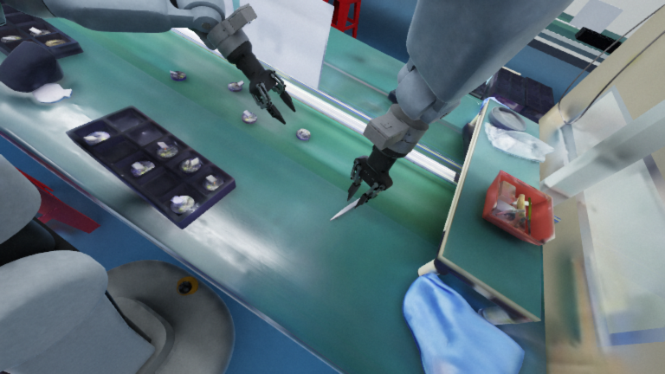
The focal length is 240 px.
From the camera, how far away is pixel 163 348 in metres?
0.69

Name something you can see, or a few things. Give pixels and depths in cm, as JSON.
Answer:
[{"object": "clear plastic bag", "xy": [529, 145], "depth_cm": 68.6}, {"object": "dark purple compartment tray", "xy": [126, 133], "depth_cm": 55.6}, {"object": "blue crumpled cloth", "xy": [436, 308], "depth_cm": 44.2}, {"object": "red plastic bin", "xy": [542, 228], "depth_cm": 46.7}]

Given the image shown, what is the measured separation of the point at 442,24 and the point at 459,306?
463 millimetres

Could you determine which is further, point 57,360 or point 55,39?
point 55,39

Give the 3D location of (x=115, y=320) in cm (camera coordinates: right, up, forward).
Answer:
(-40.8, -25.1, 45.6)

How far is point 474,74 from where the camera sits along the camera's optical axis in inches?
8.88

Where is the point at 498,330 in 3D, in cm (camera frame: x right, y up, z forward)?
(32.1, -27.7, 47.0)

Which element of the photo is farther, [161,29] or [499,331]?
[161,29]

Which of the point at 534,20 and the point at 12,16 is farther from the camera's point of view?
the point at 12,16

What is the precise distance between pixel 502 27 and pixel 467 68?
51 millimetres

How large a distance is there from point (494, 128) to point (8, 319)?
3.192 feet

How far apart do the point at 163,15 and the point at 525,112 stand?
1368 mm

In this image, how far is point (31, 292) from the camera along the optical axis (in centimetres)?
26.2

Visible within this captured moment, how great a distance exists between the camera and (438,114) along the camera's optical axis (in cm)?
35.7

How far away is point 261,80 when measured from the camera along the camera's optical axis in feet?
1.98

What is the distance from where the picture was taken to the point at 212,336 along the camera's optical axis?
0.79 m

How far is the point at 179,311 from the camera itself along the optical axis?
0.80m

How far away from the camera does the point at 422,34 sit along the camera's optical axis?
0.814 feet
